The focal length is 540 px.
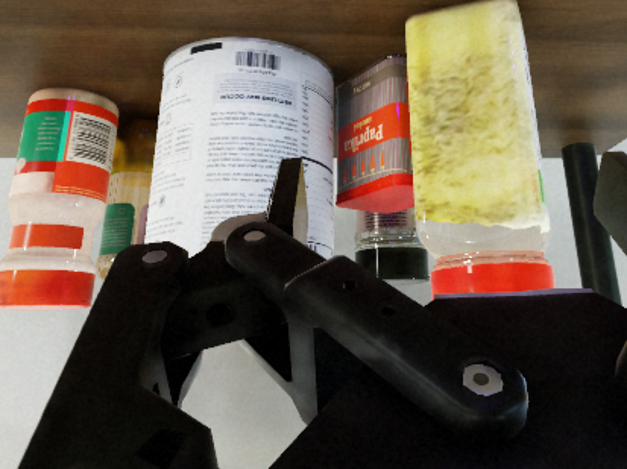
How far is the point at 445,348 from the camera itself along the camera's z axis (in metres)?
0.079

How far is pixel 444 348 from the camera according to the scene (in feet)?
0.258

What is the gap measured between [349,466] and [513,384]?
0.023 m

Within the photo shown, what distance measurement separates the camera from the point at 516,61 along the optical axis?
0.224 m

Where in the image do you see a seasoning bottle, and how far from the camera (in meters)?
(462,214), 0.226 meters

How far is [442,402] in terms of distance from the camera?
0.240 ft

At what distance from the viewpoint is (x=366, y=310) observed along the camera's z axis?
3.42 inches

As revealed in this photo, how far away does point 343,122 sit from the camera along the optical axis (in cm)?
33.1

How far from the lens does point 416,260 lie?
15.31 inches

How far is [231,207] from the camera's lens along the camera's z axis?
10.57 inches

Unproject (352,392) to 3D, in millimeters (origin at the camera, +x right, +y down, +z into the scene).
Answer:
(7, 22, 85)

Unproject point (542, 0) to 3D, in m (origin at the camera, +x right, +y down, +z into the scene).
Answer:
(0.115, -0.115, 0.237)
